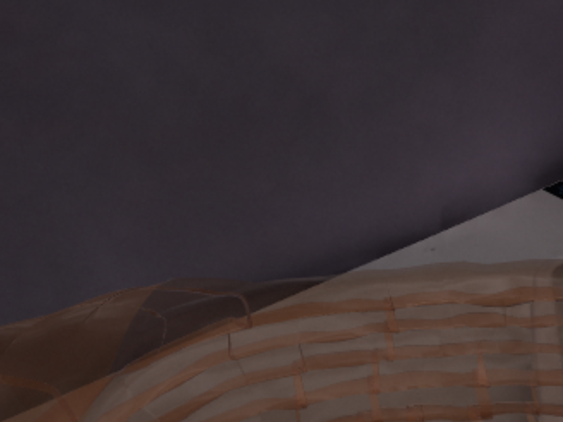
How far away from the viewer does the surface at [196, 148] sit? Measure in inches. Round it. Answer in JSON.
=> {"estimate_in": 22}
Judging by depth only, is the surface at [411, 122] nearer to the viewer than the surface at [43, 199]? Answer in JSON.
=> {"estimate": false}
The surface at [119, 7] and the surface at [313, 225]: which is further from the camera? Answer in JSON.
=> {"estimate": "surface at [313, 225]"}
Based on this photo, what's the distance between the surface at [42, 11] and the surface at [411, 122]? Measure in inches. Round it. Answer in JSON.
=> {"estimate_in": 15}
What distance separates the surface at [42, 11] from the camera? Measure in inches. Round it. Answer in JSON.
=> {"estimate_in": 19}
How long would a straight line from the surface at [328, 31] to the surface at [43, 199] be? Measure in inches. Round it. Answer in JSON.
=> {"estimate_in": 11}
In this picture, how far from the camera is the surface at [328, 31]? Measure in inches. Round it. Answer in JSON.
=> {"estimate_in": 23}
